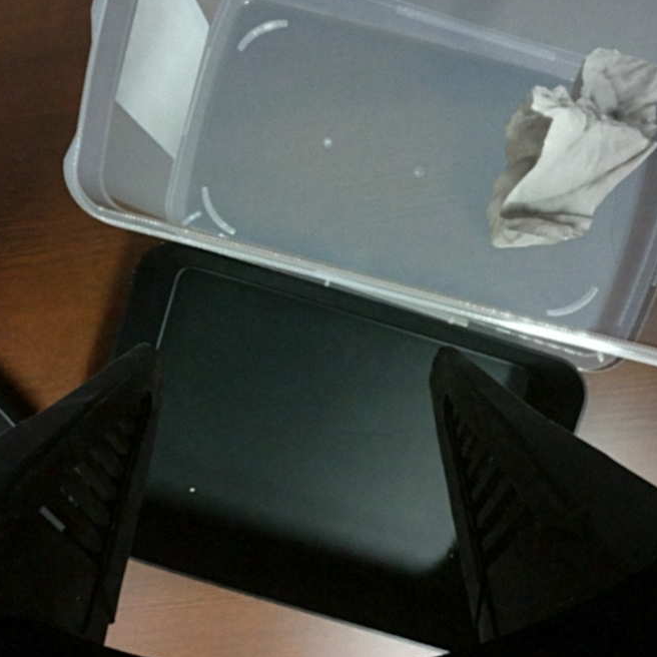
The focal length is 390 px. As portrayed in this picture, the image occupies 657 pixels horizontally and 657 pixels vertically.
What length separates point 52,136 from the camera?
249 millimetres

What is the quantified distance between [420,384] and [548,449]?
0.201m

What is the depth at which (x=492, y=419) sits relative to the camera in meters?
0.077

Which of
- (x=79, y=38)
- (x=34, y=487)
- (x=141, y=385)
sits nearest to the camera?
(x=34, y=487)

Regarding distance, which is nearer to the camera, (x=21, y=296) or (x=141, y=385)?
(x=141, y=385)

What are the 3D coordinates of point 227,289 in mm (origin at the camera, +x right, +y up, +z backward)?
(-68, 26, -255)

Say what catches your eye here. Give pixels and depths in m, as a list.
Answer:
- white crumpled tissue [605,98]: 0.215 m

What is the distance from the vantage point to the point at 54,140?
9.81 inches

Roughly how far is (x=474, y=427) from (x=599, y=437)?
0.252 meters

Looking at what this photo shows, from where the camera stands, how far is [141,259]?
0.212m

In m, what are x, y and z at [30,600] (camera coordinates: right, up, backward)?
(-0.050, -0.045, -0.062)

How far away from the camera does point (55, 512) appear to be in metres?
0.070

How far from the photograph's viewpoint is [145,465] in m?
0.098

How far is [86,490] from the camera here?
7.7 centimetres

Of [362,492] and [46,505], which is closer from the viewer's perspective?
[46,505]

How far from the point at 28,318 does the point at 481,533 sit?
29.5 cm

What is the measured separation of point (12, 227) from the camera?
25.0 centimetres

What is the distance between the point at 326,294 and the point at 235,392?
94mm
